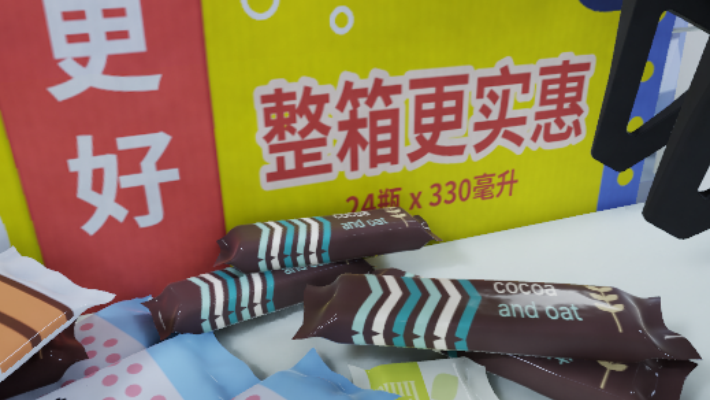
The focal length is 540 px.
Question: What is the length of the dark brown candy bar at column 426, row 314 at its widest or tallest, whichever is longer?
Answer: ~14.4 cm

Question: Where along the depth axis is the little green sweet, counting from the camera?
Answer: ~20.2 cm

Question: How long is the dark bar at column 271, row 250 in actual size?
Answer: ~11.3 cm

